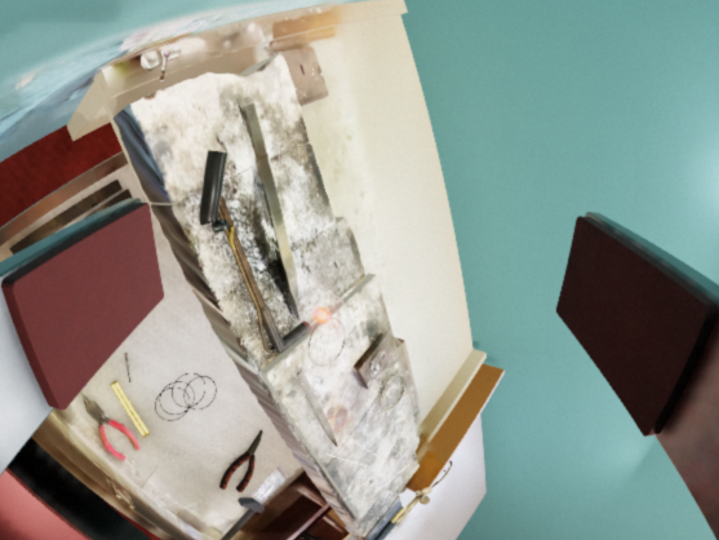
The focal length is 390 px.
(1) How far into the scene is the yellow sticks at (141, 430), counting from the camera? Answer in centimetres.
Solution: 50.0cm
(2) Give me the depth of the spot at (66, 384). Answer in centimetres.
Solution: 4.9cm
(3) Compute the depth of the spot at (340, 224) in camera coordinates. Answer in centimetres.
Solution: 47.4cm
